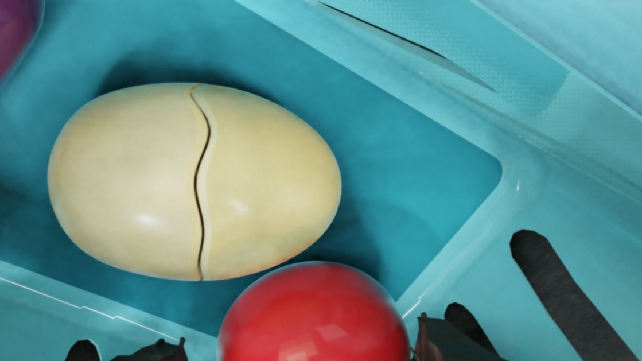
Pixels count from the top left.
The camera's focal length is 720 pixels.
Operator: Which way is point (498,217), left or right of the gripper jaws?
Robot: Right
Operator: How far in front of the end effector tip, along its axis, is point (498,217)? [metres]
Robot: 0.021 metres
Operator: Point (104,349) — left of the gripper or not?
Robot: Yep
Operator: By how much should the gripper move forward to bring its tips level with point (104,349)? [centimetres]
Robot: 0.5 centimetres
